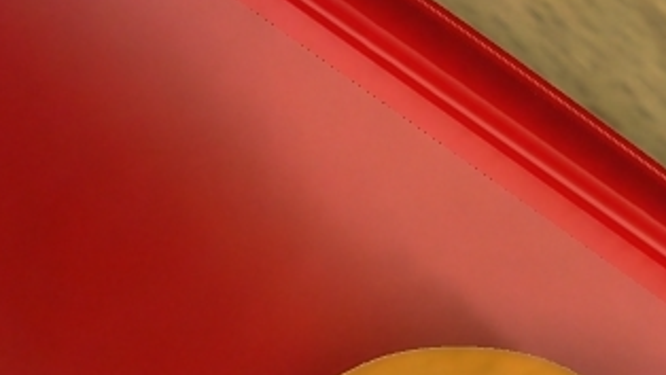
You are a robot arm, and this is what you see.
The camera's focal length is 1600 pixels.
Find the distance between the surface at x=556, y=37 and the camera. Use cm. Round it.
18
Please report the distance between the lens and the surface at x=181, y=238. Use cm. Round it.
18
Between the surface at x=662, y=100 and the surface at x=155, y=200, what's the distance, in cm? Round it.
6
